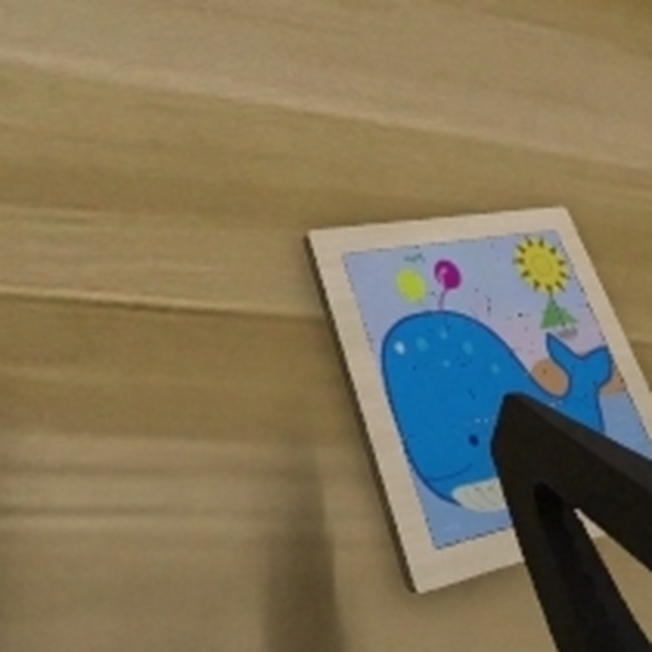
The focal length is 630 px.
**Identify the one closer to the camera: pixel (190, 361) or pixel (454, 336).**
Pixel (190, 361) is nearer the lens.

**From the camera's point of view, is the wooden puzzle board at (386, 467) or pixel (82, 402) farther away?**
The wooden puzzle board at (386, 467) is more distant.

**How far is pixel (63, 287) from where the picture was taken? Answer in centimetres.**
Approximately 17 cm.

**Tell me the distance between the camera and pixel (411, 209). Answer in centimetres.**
Depth: 23 cm.

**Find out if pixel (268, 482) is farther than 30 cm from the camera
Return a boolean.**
False

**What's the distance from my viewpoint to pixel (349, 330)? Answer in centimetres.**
About 20 cm.

